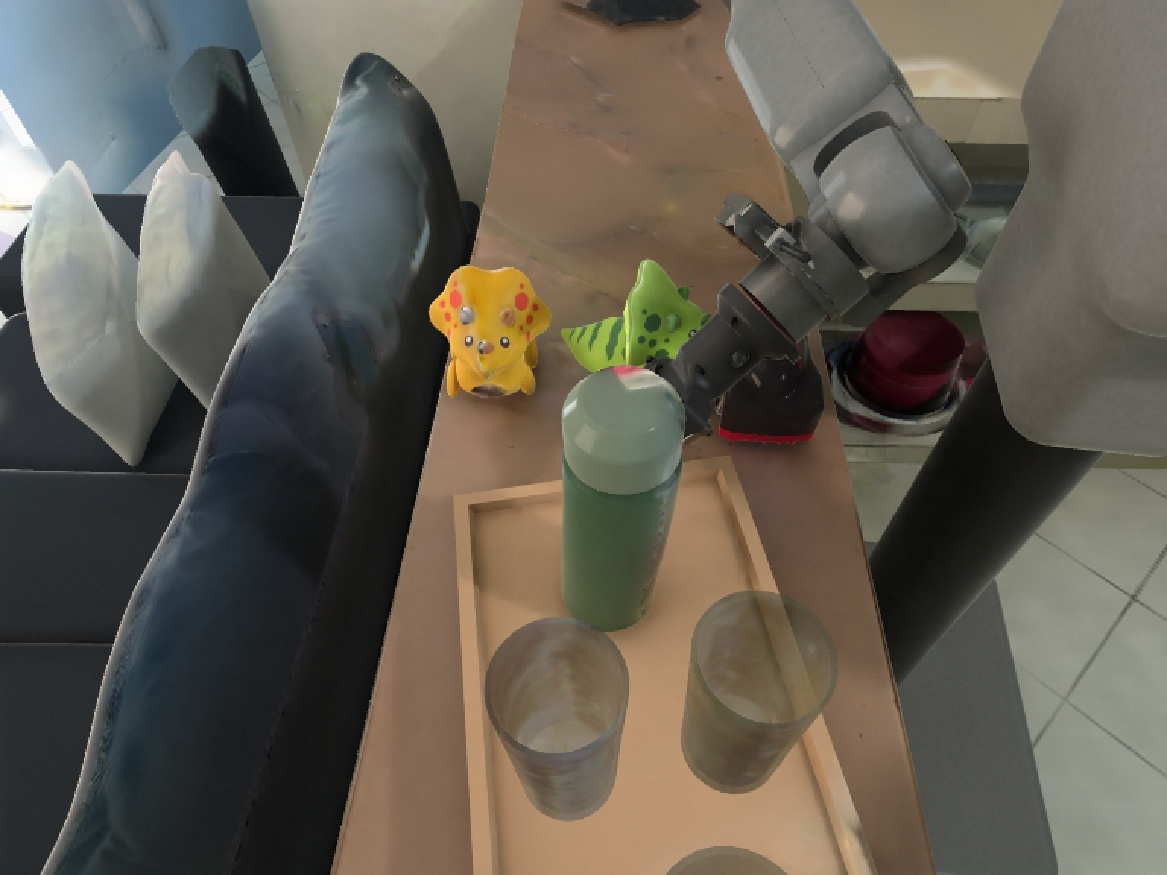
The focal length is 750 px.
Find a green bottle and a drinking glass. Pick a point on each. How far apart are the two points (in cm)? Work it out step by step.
Green bottle: pixel (608, 570), depth: about 45.1 cm
Drinking glass: pixel (544, 676), depth: about 42.4 cm
Offset across the image: about 6.6 cm
Depth offset = 45.1 - 42.4 = 2.7 cm
Distance = sqrt(offset across the image^2 + depth offset^2) = sqrt(6.6^2 + 2.7^2) = 7.1 cm
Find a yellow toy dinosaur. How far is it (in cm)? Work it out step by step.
Position in the image: (493, 350)
Opposite edges: (489, 270), (489, 397)
Span in pixels = 397 - 270 = 127 px
Real span: about 11.5 cm
Depth = focal length * real span / span in pixels = 750 * 11.5 / 127 = 67.9 cm
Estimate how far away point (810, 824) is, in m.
0.45
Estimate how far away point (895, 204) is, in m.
0.48
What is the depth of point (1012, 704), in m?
1.22
